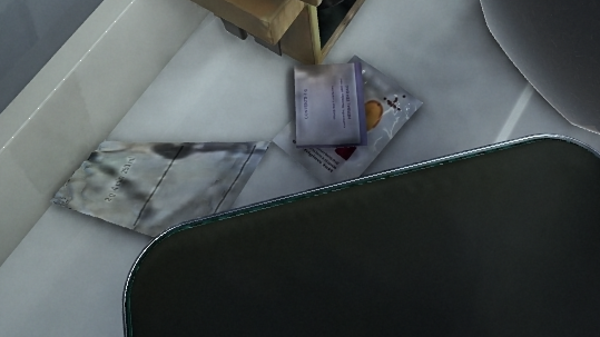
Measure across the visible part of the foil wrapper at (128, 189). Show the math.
Actual span ≈ 15.0 cm
Edges: (60, 189), (243, 189)
Apparent span = 243 − 60 = 183 px
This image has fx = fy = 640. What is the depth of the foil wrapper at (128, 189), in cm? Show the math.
Distance = focal length × actual span / apparent span = 640 × 15.0 / 183 = 52.5 cm
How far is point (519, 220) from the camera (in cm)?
30.1
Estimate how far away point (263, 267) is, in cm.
29.6
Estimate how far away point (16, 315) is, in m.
0.50
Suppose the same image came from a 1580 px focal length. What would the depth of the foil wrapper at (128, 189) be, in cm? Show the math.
Distance = focal length × actual span / apparent span = 1580 × 15.0 / 183 = 129.5 cm
